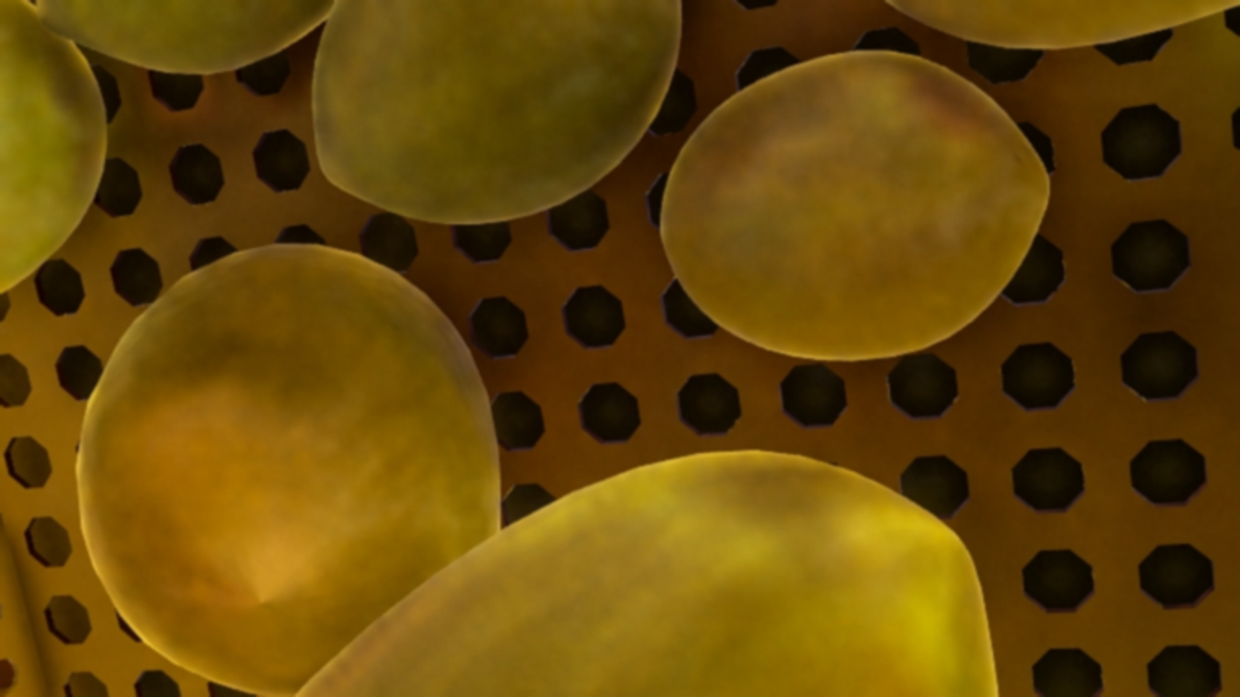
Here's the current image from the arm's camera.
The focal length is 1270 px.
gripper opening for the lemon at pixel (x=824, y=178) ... 5.1 cm
